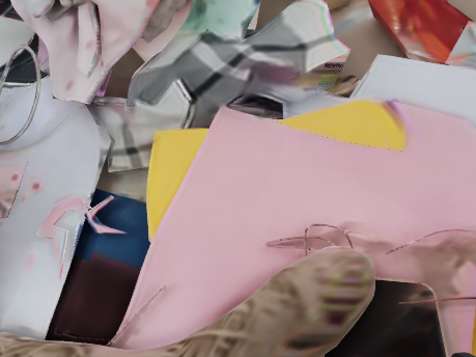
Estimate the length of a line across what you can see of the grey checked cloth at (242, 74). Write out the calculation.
Real span ≈ 20.0 cm
Endpoints: (106, 130), (334, 38)
Span in the image = √((334 - 106)² + (130 - 38)²) = 246 px
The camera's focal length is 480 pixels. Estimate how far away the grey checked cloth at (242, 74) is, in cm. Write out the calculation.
Depth = focal length · real span / span in the image = 480 · 20.0 / 246 = 39.0 cm
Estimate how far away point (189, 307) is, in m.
0.289
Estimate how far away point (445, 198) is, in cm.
34.5
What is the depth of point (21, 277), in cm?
32.4
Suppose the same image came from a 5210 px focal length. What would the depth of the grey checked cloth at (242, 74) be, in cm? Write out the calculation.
Depth = focal length · real span / span in the image = 5210 · 20.0 / 246 = 423.6 cm
